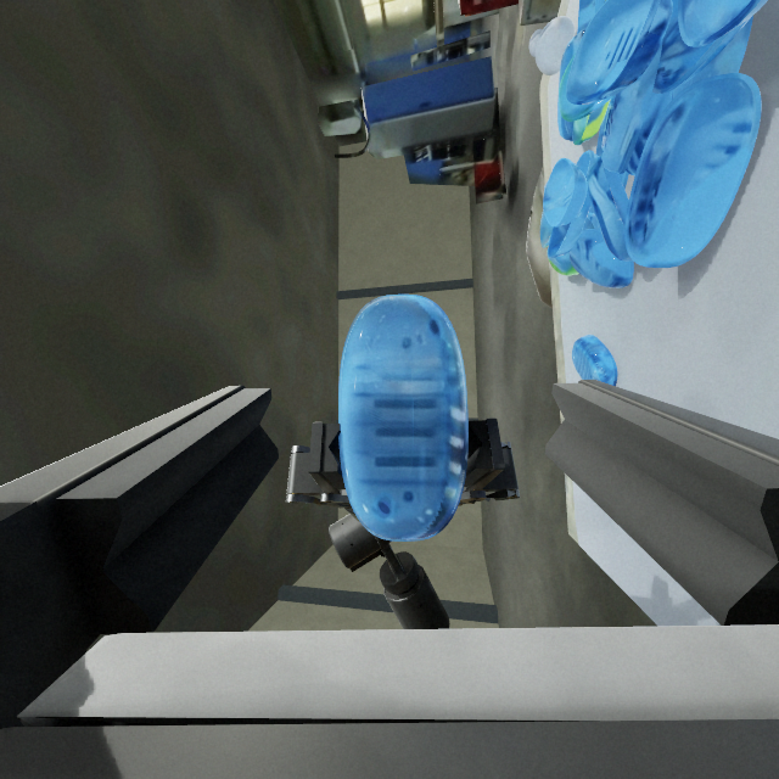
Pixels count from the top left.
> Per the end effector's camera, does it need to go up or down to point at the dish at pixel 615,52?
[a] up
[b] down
[a]
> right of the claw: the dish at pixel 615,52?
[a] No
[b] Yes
[b]
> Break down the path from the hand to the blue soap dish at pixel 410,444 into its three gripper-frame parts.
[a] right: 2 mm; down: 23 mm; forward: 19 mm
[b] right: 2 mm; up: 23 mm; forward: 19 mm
[a]
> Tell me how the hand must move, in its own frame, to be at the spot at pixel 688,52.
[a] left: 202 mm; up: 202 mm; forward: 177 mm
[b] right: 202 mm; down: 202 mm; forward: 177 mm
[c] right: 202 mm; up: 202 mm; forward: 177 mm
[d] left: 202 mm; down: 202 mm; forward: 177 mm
[c]
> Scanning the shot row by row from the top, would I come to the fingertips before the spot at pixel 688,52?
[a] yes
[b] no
[b]
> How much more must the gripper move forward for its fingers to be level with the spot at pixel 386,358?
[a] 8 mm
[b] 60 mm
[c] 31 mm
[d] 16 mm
[c]
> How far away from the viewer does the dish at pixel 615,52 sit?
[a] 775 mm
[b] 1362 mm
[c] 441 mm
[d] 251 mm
[d]
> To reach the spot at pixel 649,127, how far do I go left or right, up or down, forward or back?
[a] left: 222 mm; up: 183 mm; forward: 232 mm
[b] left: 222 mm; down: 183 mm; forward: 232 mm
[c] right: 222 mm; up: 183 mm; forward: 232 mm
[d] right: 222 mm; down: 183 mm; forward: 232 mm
[c]
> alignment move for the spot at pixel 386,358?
left: 8 mm; up: 11 mm
